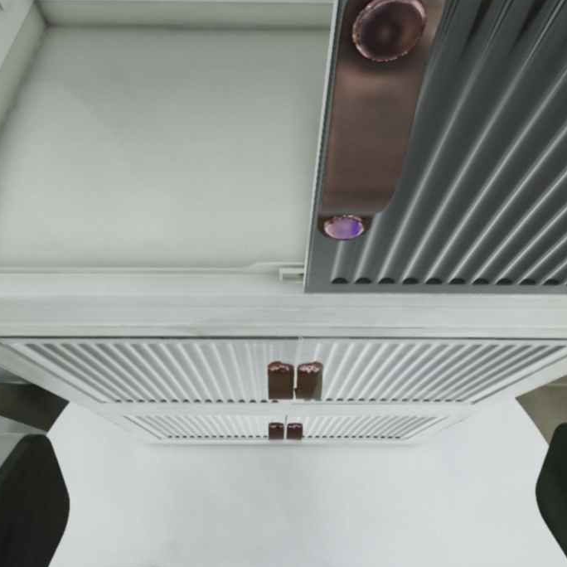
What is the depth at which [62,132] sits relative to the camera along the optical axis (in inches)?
12.40

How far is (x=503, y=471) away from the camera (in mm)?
712

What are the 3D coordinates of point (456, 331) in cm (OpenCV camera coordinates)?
(10.6, 2.9, 26.1)

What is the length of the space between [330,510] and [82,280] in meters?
0.61

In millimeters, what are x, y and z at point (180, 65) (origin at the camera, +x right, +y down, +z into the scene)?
(-87, -185, 353)

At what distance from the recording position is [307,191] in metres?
0.29

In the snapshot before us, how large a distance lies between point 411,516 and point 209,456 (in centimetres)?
33.7

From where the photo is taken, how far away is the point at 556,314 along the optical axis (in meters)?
0.24

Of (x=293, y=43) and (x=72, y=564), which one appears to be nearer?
(x=293, y=43)

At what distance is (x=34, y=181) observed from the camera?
293 millimetres

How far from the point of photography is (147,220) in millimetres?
279

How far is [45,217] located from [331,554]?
632 millimetres

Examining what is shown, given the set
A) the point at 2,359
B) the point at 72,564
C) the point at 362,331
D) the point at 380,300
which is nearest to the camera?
the point at 380,300

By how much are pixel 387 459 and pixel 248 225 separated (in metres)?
0.58

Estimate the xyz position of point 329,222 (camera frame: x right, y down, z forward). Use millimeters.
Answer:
(16, -22, 151)

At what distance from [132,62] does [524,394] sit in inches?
64.12

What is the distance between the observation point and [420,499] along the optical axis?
0.69 m

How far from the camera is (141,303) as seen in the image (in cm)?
22.3

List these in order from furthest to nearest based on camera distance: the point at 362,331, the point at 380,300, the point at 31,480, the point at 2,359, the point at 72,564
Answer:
the point at 72,564
the point at 2,359
the point at 362,331
the point at 380,300
the point at 31,480

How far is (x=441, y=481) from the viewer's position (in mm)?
703

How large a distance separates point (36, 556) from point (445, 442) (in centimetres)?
76.9

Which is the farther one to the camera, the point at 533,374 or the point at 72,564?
the point at 72,564

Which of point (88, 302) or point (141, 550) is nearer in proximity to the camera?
point (88, 302)
